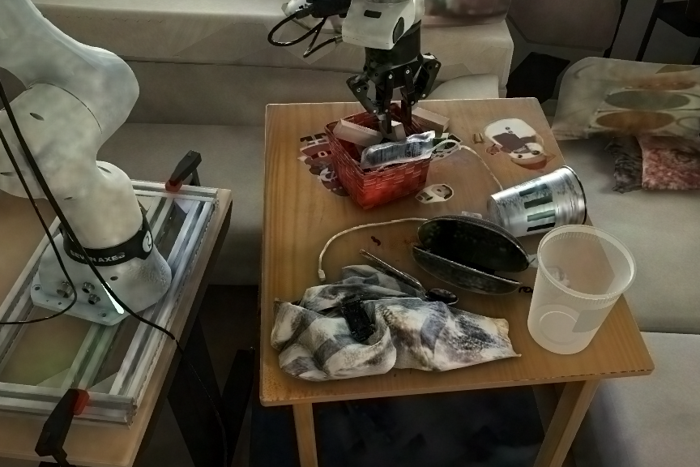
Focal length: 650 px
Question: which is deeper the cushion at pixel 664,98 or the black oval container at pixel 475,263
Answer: the cushion

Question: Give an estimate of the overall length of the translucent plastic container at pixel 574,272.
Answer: 16.5 cm

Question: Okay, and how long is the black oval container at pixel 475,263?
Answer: 15.7 cm

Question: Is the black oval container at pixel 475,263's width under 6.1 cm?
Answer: no

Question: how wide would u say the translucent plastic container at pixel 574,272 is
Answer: 10.7 cm

